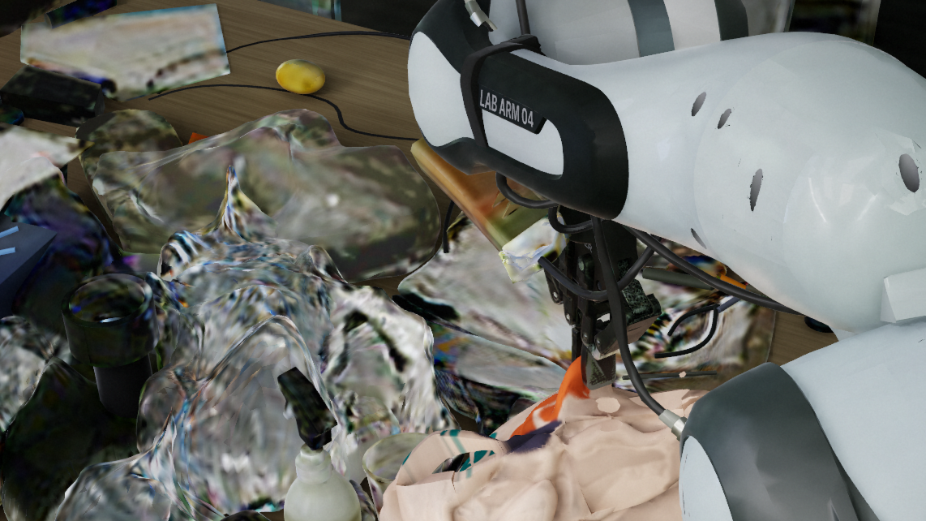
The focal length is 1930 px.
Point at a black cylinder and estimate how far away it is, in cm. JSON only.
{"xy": [142, 335], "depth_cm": 184.7}
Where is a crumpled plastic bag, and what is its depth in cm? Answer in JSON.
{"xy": [392, 364], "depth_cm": 188.2}
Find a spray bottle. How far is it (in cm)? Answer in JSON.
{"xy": [308, 515], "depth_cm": 166.5}
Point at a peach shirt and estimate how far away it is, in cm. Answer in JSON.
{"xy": [520, 512], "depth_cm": 126.1}
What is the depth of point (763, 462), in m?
0.69
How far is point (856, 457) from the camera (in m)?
0.68
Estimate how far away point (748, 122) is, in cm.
77.1
